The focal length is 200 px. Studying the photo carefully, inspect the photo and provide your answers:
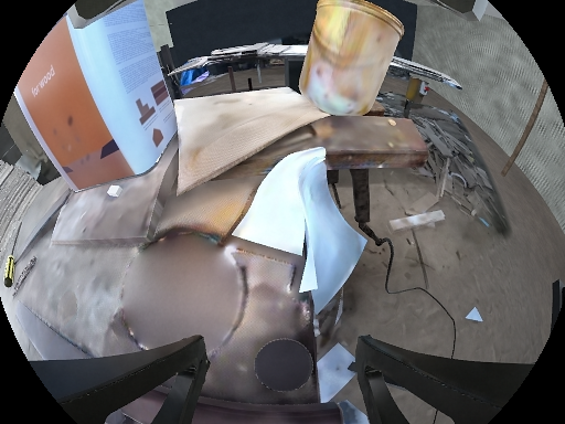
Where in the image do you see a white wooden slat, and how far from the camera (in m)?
[412, 222], 1.301 m

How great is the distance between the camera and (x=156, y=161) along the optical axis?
18.5cm

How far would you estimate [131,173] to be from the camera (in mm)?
174

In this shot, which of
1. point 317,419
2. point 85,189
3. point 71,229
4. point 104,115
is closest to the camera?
point 317,419

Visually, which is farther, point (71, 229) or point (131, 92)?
point (71, 229)

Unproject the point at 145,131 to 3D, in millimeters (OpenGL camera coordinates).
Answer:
(-139, 81, -161)

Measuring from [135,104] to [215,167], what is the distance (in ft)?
0.36

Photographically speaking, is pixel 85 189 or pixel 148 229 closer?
pixel 148 229

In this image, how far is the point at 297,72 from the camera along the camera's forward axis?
1.16 m

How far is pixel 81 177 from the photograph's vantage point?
6.49 inches

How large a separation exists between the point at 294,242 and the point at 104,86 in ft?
0.67

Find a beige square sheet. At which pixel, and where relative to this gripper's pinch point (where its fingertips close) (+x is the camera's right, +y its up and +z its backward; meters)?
[246, 127], offset (-0.033, 0.136, -0.107)

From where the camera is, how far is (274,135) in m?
0.17

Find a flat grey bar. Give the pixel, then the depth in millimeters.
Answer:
(65, 198), 173 millimeters

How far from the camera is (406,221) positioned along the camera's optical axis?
1.31 metres

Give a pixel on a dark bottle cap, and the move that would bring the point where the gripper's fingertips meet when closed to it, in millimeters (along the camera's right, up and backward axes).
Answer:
(286, 366), offset (3, -19, -12)

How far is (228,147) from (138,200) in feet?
0.34

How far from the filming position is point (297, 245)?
129mm

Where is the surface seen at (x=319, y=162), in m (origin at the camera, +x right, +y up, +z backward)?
(0.031, 0.042, -0.168)

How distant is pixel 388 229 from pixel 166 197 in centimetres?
145.3

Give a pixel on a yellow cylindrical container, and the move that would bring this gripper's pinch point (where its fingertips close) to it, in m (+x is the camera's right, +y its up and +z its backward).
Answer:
(344, 32), offset (0.056, 0.215, -0.055)

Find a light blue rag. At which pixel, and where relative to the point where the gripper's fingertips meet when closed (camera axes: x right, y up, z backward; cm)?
(297, 207), offset (1.1, 6.1, -7.8)

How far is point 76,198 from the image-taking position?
177 mm
